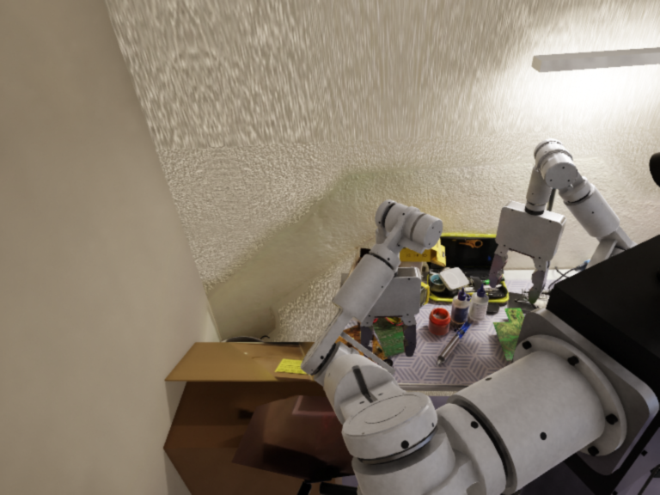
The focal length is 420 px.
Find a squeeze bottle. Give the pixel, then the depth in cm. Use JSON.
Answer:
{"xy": [479, 308], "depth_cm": 130.7}

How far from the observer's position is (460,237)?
4.743 ft

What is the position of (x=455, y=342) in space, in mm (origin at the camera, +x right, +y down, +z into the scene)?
(378, 285, 1258)

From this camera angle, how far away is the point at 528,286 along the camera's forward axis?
1.45m

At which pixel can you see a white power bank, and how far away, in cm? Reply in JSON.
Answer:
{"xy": [458, 281], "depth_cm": 144.2}

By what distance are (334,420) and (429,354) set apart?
1.137ft

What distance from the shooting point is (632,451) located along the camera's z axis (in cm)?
50.8

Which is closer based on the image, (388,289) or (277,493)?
(388,289)

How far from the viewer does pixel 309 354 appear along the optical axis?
0.80 meters

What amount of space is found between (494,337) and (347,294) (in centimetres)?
70.0

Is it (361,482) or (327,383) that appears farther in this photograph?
(327,383)

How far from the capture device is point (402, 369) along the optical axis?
121.8 cm

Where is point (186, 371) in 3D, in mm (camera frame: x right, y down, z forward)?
(-471, 409, 1382)

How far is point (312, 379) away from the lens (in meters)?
1.31

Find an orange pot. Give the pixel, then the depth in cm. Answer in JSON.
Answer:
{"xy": [440, 319], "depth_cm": 130.4}

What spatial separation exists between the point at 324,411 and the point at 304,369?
1.855 feet

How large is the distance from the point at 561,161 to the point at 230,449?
1208 mm

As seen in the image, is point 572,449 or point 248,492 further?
point 248,492

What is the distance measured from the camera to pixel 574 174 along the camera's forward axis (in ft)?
2.95

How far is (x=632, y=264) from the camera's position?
1.822ft
